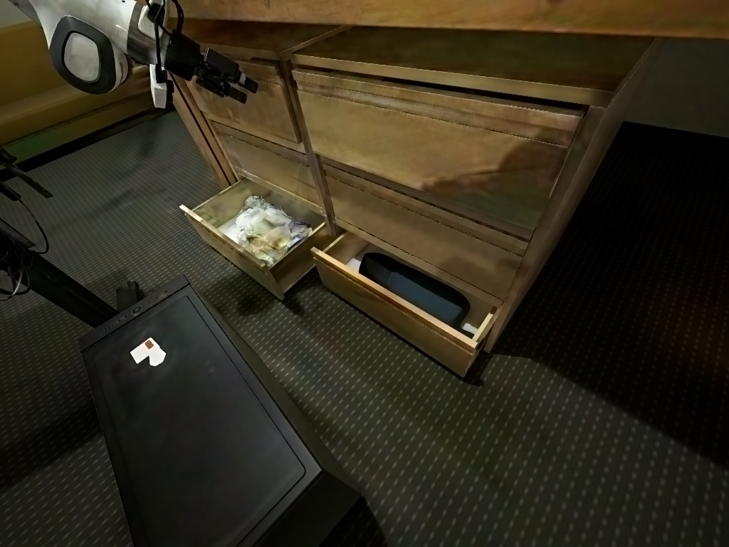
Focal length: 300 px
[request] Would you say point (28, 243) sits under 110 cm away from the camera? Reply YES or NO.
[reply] YES
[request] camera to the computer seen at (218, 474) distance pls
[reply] 42.1 cm
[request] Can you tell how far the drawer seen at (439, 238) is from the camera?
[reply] 75.6 cm
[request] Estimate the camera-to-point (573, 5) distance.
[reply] 30.2 cm
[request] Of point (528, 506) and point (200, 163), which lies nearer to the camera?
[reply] point (528, 506)
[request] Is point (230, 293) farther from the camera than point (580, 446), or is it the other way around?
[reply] point (230, 293)
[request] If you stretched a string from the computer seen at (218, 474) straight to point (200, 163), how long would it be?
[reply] 216.9 cm
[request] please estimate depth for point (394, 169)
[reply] 67.5 cm
